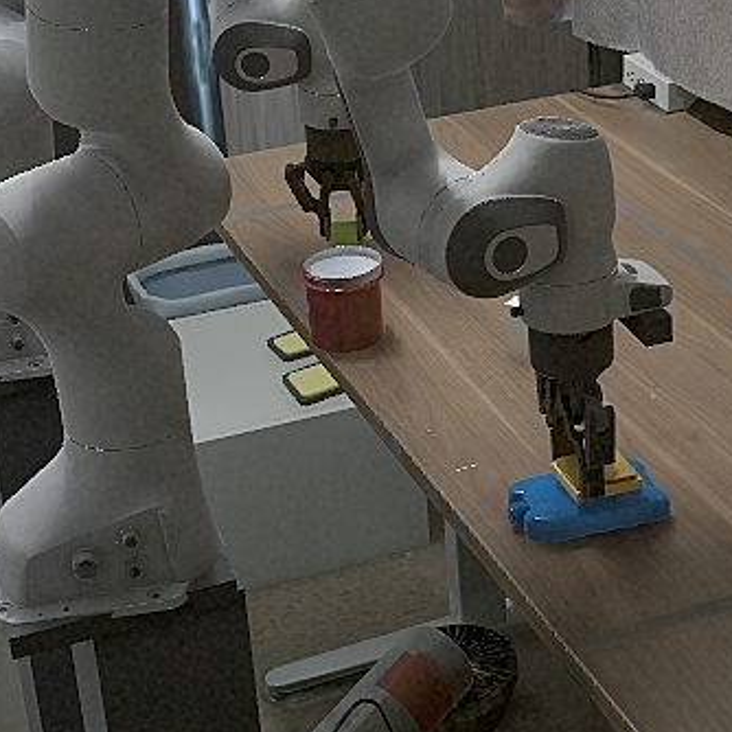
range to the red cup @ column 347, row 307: 2.15 m
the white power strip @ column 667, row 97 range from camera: 2.76 m
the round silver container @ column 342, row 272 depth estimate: 2.17 m
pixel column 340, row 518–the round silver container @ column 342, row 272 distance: 1.24 m
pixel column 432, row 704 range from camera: 2.82 m
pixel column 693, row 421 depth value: 1.99 m
